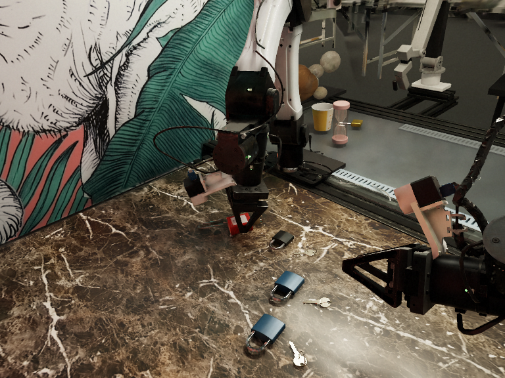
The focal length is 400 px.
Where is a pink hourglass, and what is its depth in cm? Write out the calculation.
Pixel: (338, 136)
Edge pixels: (339, 144), (341, 100)
Size in the image = √((341 − 339)² + (144 − 100)²) = 44 px
Real size ≈ 11.8 cm
Distance from the camera = focal length × real size ÷ size in the image = 400 × 11.8 ÷ 44 = 107.3 cm
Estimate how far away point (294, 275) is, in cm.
65.8
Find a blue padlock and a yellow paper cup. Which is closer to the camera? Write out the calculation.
Blue padlock: at (287, 279), depth ≈ 65.1 cm
Yellow paper cup: at (319, 115), depth ≈ 116.9 cm
Compare the depths: 65.1 < 116.9
Closer to the camera: blue padlock
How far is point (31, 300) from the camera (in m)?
0.672
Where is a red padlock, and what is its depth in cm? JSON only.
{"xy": [233, 226], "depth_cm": 78.0}
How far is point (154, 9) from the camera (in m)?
0.946
